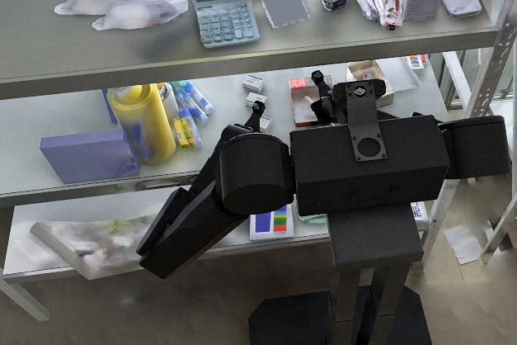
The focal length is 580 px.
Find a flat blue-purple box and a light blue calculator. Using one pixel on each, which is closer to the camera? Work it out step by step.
Flat blue-purple box: at (80, 155), depth ≈ 144.1 cm
Light blue calculator: at (223, 16), depth ≈ 125.1 cm
Compare the depths: 125.1 < 144.1
Closer to the camera: light blue calculator
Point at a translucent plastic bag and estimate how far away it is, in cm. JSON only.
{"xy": [115, 16], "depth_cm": 124.4}
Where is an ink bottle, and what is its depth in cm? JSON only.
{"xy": [335, 0], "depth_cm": 125.7}
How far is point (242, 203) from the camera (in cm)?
100.8
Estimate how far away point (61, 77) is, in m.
1.19
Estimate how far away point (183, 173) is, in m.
1.55
